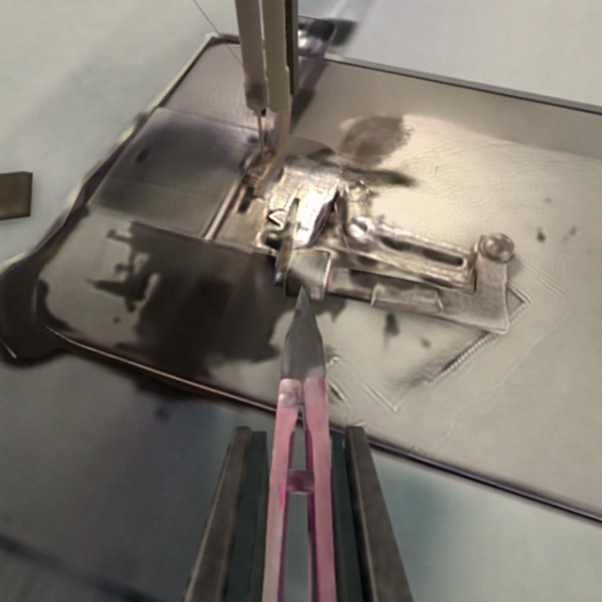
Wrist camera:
<question>I'd like the distance from the camera to the sewing machine slide plate at 179,151. Answer in centimetres. No need to be exact. Digits only.</question>
<answer>18</answer>
<question>I'd like the distance from the camera to the silver sewing machine guide at 319,275. Answer in centimetres. No need to be exact. Digits only.</question>
<answer>14</answer>
<question>I'd like the distance from the camera to the pink thread snips at 308,393. Answer in centimetres. No need to be exact. Digits only.</question>
<answer>10</answer>
<question>I'd like the distance from the camera to point 219,260. Answer in centimetres. No need to be exact. Digits only.</question>
<answer>15</answer>
<question>I'd like the distance from the camera to point 525,482. Answer in centimetres. No need to be exact. Digits only.</question>
<answer>12</answer>
